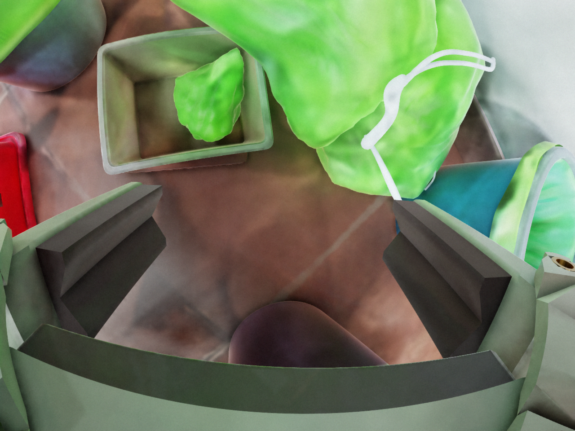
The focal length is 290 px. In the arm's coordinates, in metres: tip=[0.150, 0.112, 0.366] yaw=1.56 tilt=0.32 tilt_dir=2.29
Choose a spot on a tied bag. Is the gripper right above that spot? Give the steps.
Tied bag: at (361, 41)
Spot straight below the gripper: (225, 184)
Offset right in the picture ~ 0.090 m
Offset up in the picture ~ 0.138 m
Picture right, in the arm's axes = (cos(yaw), sin(yaw)) = (cos(1.56), sin(1.56)) = (0.011, 1.000)
Picture up, in the arm's axes = (-sin(yaw), cos(yaw)) = (-1.000, 0.011)
Move = offset right * picture right + offset up * picture up = 0.090 * (0.011, 1.000) + 0.138 * (-1.000, 0.011) = (-0.137, 0.092) m
Goal = tip + move = (0.150, 0.112) + (-0.137, 0.092) = (0.013, 0.204) m
Distance to move = sqrt((-0.137)**2 + 0.092**2) = 0.165 m
Lined up (within 0.02 m)? 0.165 >= 0.02, so no
